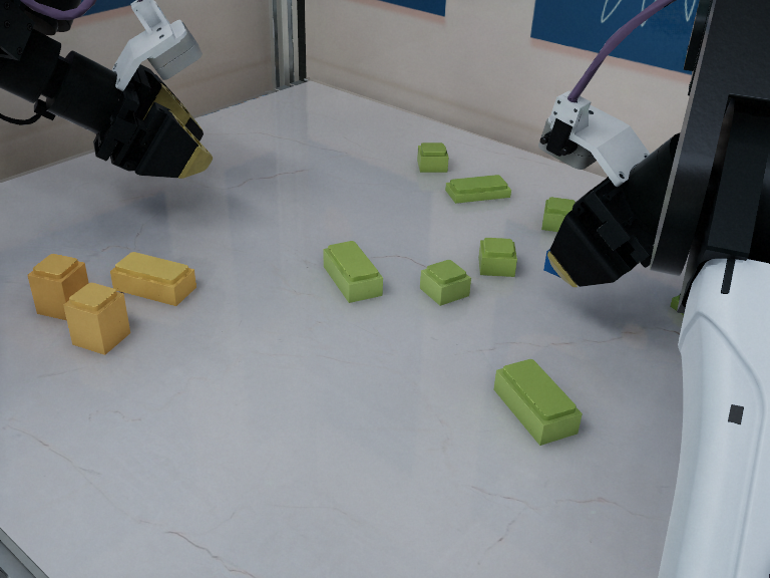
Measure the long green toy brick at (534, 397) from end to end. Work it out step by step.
Physical span ≈ 6.6 cm
Edges: (507, 365), (567, 437)
Span in the image = √((567 − 507)² + (437 − 365)²) = 94 px
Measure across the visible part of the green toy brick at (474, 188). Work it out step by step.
Physical span ≈ 6.5 cm
Edges: (447, 191), (508, 185)
Span in the image = √((508 − 447)² + (191 − 185)²) = 61 px
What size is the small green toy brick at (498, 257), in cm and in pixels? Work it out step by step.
Physical span ≈ 3.6 cm
Edges: (478, 257), (517, 257)
Span in the image = 517 − 478 = 39 px
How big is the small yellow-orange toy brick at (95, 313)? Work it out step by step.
Physical span ≈ 5.7 cm
Edges: (90, 283), (104, 354)
Span in the image = √((104 − 90)² + (354 − 283)²) = 72 px
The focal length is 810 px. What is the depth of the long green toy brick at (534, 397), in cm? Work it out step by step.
Distance = focal length × physical span ÷ span in the image = 810 × 6.6 ÷ 94 = 56.9 cm
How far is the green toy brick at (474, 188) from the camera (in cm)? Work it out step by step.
Distance = focal length × physical span ÷ span in the image = 810 × 6.5 ÷ 61 = 86.3 cm
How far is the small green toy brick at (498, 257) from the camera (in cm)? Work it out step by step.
Distance = focal length × physical span ÷ span in the image = 810 × 3.6 ÷ 39 = 74.8 cm
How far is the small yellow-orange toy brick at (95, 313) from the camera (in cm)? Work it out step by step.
Distance = focal length × physical span ÷ span in the image = 810 × 5.7 ÷ 72 = 64.1 cm
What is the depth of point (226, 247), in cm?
76.8
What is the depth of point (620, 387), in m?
0.61
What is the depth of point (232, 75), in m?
1.15
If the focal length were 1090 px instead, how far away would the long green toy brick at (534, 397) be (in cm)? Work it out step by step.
Distance = focal length × physical span ÷ span in the image = 1090 × 6.6 ÷ 94 = 76.5 cm
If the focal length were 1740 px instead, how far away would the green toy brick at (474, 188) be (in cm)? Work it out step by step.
Distance = focal length × physical span ÷ span in the image = 1740 × 6.5 ÷ 61 = 185.4 cm
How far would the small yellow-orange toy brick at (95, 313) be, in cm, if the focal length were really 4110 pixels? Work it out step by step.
Distance = focal length × physical span ÷ span in the image = 4110 × 5.7 ÷ 72 = 325.4 cm
